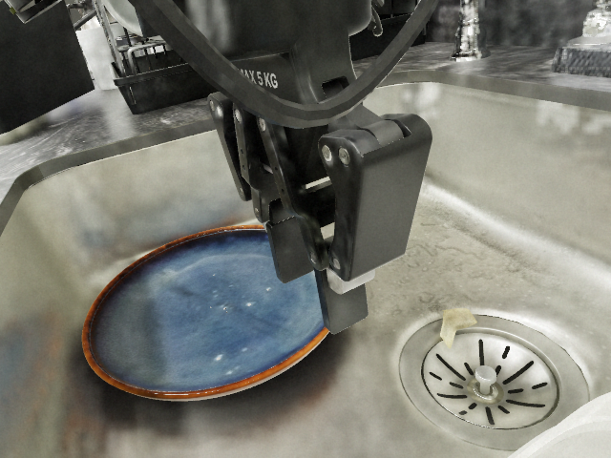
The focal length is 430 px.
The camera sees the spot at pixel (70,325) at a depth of 13.5 inches.
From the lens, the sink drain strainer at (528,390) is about 11.5 inches away.
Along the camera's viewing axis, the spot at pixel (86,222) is 15.7 inches out.
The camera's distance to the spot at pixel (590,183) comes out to 12.7 inches.
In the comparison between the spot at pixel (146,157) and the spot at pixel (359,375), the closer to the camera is the spot at pixel (359,375).
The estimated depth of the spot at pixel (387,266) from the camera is 15.9 inches.
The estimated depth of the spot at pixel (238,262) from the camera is 16.4 inches.
